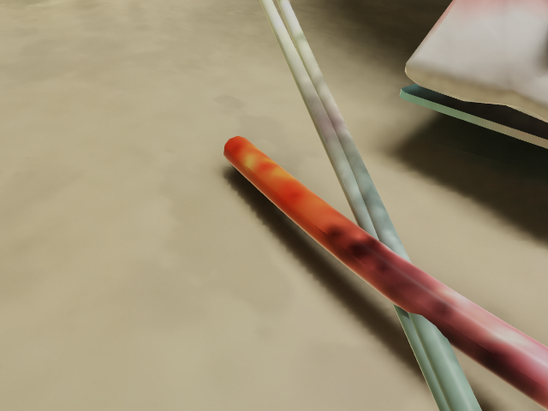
Going straight from the thin pale rods at [365, 191] to the point at [234, 32] covers 6 inches.
From the look of it, the thin pale rods at [365, 191] are 3 inches from the camera.
Weighing the slender red-orange rod at [491, 349] against the point at [418, 9] for camera distance, the nearer is the slender red-orange rod at [491, 349].
From where the picture was taken, the point at [234, 32] is about 8 inches away.
The image puts the point at [413, 408] at a depth of 3 inches.
